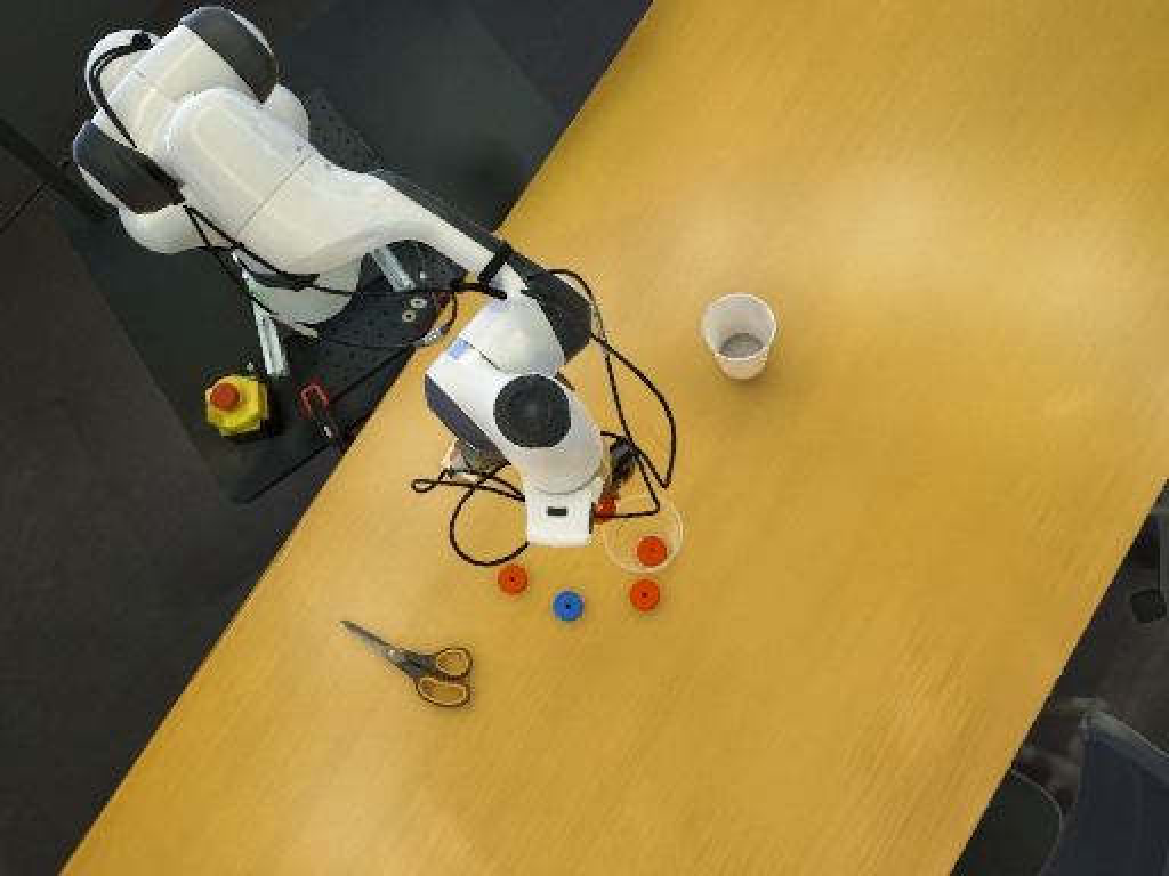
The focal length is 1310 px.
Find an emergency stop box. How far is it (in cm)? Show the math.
Location: (247, 420)
Endpoints: (207, 413), (280, 406)
Apparent span = √((280 − 207)² + (413 − 406)²) = 73 px
True span ≈ 10.2 cm
Distance from the camera = focal length × true span ÷ apparent span = 1310 × 10.2 ÷ 73 = 183.0 cm
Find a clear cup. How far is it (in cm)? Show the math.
Location: (624, 539)
Endpoints: (612, 557), (682, 520)
Apparent span = √((682 − 612)² + (557 − 520)²) = 79 px
True span ≈ 9.5 cm
Distance from the camera = focal length × true span ÷ apparent span = 1310 × 9.5 ÷ 79 = 157.5 cm
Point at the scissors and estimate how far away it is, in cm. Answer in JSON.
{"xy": [396, 660], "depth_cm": 166.2}
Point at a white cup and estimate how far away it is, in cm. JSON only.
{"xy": [747, 322], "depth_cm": 168.7}
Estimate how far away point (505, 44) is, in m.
3.107
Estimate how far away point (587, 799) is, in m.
1.581
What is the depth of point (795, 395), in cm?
169.0
